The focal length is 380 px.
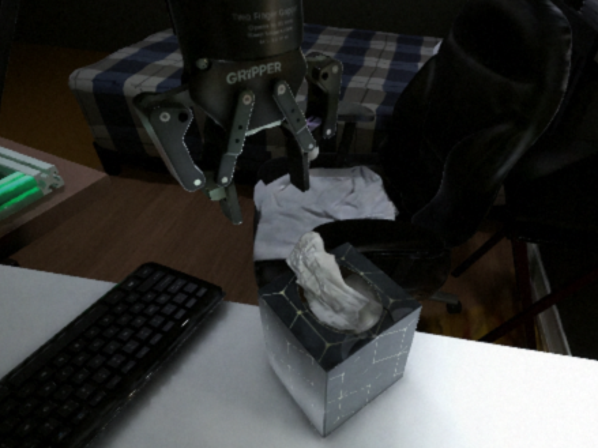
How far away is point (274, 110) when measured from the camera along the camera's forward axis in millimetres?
267

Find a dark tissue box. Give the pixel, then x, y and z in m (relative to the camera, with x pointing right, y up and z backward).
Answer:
[363, 335], at (0.058, -0.096, -0.318)

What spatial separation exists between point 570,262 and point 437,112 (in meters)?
0.737

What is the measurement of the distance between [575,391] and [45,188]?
33.86 inches

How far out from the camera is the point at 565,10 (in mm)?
1353

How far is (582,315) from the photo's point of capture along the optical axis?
1.043 m

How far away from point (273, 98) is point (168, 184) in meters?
1.910

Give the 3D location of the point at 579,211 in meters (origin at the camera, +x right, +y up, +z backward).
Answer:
(0.643, 0.029, -0.774)

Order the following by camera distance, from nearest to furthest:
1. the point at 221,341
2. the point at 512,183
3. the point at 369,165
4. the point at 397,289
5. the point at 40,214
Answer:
the point at 397,289 < the point at 221,341 < the point at 40,214 < the point at 512,183 < the point at 369,165

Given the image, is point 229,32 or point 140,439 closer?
point 229,32

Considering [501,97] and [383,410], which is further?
[501,97]

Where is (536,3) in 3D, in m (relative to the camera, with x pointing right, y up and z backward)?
(0.468, 0.432, -0.688)

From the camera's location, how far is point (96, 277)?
1.591 meters

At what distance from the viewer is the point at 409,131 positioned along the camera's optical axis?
1072 millimetres

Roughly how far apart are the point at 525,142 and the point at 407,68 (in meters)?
1.294

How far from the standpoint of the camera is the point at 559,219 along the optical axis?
75.6 centimetres

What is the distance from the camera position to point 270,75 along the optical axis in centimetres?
25.2

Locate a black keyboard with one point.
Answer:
(19, 422)

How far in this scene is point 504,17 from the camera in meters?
0.737
